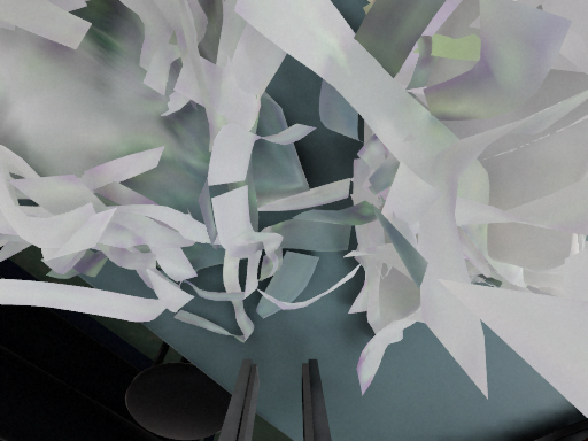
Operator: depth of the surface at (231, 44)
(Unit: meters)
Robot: 0.066 meters
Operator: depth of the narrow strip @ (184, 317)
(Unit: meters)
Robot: 0.142 meters
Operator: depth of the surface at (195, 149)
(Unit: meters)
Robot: 0.094 meters
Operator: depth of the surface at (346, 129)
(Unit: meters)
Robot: 0.066 meters
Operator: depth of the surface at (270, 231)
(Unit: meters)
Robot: 0.106 meters
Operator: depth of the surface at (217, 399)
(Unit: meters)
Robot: 0.623 meters
